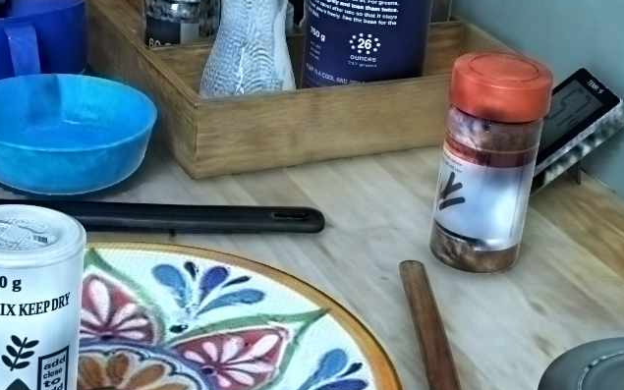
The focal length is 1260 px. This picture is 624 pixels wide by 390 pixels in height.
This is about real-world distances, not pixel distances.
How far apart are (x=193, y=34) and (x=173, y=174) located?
0.116m

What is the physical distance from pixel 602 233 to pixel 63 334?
1.334 ft

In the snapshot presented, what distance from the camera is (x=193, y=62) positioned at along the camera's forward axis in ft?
2.843

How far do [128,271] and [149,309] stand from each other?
0.029 m

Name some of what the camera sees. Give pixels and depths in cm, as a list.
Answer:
- light blue bowl (77, 121): 82.8 cm
- small white shaker (13, 358): 46.9 cm
- brown stick (425, 300): 66.6 cm
- salt grinder (248, 27): 80.5 cm

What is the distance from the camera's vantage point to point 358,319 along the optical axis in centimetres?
63.4

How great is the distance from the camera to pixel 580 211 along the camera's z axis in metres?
0.801

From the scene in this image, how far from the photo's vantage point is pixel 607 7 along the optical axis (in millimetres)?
821

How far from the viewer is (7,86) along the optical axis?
0.807 metres

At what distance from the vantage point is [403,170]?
2.738ft

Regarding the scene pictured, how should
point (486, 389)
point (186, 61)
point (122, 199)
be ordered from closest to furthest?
1. point (486, 389)
2. point (122, 199)
3. point (186, 61)

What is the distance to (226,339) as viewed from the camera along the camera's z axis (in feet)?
2.059

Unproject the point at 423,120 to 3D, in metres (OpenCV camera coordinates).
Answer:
(0.076, -0.051, 0.857)

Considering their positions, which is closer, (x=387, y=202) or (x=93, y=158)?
(x=93, y=158)

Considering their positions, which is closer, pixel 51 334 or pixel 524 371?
pixel 51 334

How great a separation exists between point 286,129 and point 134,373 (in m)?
0.255

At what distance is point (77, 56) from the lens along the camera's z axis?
0.867m

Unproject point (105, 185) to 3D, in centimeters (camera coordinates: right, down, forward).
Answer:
(-12.2, -0.6, 75.4)
